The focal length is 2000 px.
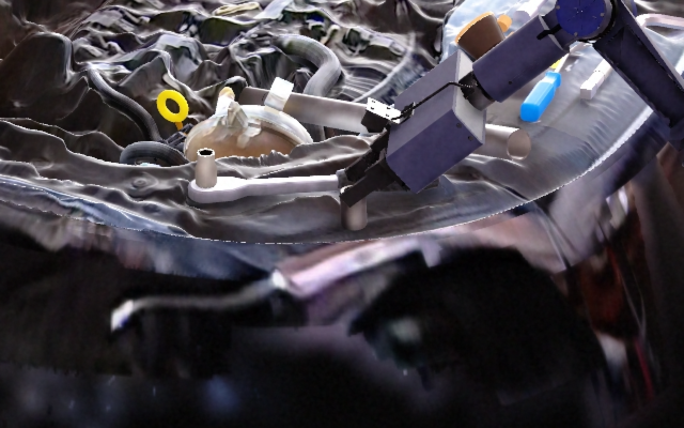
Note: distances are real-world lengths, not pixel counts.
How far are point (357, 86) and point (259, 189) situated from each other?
1.661ft

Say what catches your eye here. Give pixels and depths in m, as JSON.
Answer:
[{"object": "small socket", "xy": [202, 168], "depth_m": 1.996}, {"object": "blue screwdriver", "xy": [535, 109], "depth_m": 2.184}, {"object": "thin hose", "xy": [148, 120], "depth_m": 2.384}, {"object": "thick engine hose", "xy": [290, 45], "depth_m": 2.513}, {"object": "ratchet", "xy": [235, 188], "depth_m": 2.009}]

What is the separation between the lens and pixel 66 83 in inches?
96.69

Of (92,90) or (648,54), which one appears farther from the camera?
(92,90)

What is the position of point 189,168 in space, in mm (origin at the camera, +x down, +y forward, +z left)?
(-47, 2056, 157)

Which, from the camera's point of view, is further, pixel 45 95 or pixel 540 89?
pixel 45 95

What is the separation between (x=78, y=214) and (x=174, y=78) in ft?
1.773

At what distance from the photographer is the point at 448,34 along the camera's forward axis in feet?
7.954

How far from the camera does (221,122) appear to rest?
7.296 feet

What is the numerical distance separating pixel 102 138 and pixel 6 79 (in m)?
0.196

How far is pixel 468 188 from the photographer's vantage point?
2.068 meters

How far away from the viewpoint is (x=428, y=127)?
1853 mm

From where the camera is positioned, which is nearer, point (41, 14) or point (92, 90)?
point (92, 90)

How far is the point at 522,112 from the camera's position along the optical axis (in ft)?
7.185

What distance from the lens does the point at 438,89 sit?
1892 mm

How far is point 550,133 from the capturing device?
7.135 feet

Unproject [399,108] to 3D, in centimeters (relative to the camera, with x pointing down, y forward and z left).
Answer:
(-10.3, 195.6, -5.6)
